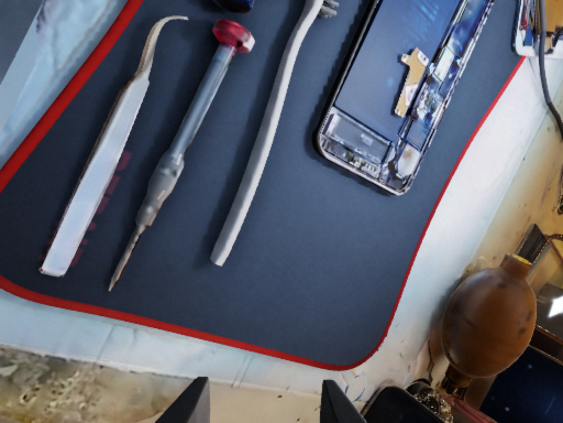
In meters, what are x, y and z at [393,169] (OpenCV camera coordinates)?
(0.065, -0.024, 0.230)

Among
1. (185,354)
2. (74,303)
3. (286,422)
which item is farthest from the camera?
(286,422)

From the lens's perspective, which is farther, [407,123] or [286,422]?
[286,422]

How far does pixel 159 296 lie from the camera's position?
0.600 ft

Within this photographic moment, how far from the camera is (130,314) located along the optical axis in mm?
178

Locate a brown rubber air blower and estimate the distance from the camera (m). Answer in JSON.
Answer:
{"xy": [484, 300], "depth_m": 0.265}

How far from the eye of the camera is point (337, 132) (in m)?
0.202

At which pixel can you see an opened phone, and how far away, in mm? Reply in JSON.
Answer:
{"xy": [371, 84], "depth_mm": 205}

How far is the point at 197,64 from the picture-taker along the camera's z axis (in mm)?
165

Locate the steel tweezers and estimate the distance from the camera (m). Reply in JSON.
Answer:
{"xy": [102, 170], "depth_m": 0.153}

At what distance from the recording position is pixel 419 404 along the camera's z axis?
271mm

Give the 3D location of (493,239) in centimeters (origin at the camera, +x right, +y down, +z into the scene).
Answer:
(16.7, 2.2, 31.2)

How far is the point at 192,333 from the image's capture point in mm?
196

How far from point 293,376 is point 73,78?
0.645 feet

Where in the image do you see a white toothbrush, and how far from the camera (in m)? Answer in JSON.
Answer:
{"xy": [283, 85], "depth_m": 0.176}

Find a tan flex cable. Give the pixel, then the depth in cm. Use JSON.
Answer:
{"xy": [416, 71], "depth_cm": 21.3}

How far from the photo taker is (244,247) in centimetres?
19.8

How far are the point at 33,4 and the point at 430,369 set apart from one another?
833mm

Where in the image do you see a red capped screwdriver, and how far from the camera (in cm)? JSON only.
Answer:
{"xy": [172, 164], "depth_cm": 16.0}

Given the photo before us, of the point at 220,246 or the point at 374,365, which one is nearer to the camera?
the point at 220,246

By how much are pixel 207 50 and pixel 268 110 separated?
3.6cm

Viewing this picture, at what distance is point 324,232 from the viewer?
0.222m

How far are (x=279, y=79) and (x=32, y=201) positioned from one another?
0.364 feet
